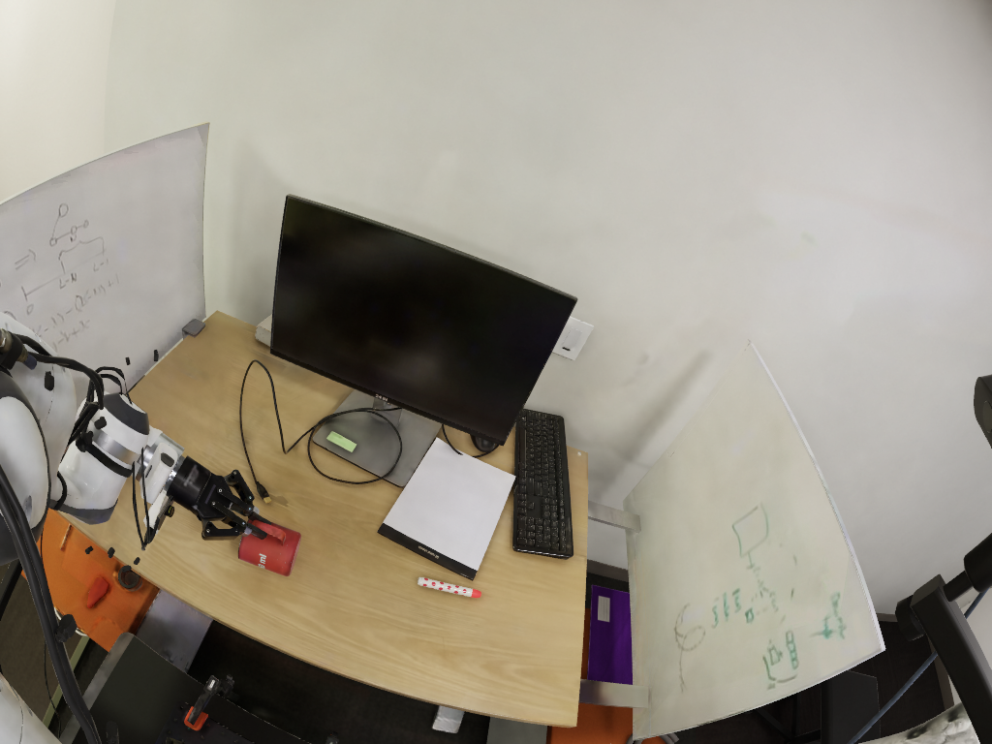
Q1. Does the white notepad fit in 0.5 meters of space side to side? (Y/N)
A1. Y

